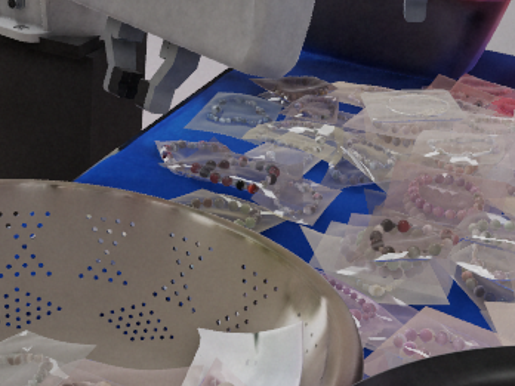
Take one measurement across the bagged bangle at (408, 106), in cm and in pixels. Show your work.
Physical size: about 8.7 cm
Edge pixels: (364, 106), (458, 106)
Apparent size = 458 - 364 = 94 px
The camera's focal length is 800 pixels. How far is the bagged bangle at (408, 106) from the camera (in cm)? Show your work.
Distance from the camera = focal length * physical size / apparent size = 800 * 8.7 / 94 = 74.0 cm
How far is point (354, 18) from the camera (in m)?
0.943
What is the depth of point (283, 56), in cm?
44.8
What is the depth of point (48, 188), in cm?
43.4
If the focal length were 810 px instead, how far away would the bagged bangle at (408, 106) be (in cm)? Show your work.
Distance from the camera = focal length * physical size / apparent size = 810 * 8.7 / 94 = 75.0 cm
